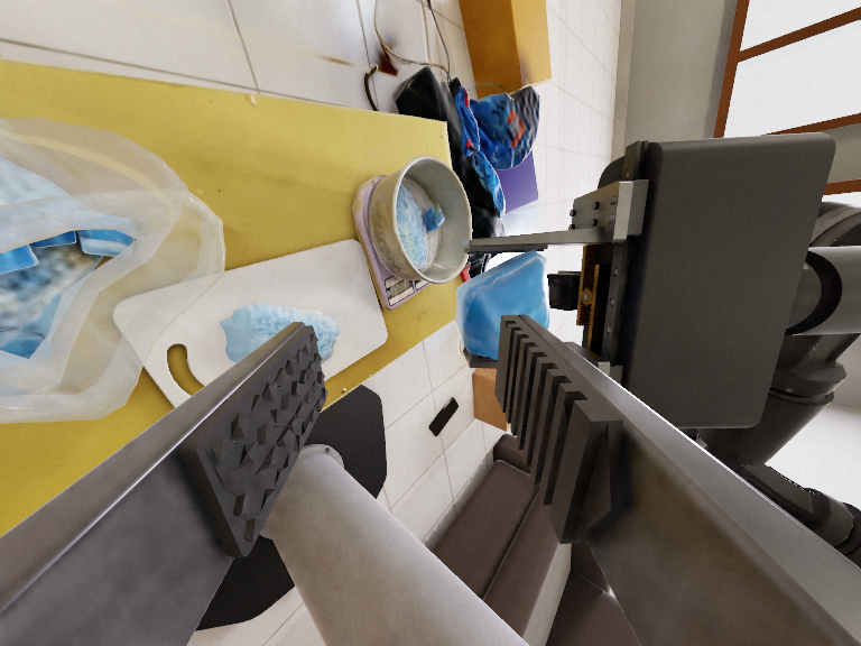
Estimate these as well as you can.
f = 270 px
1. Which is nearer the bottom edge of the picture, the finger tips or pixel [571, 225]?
the finger tips
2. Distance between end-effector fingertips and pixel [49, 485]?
approximately 42.3 cm
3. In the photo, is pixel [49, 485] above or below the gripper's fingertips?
below
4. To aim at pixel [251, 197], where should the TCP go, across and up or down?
left by 20.8 cm; up by 5.8 cm
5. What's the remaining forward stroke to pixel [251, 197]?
approximately 31.9 cm
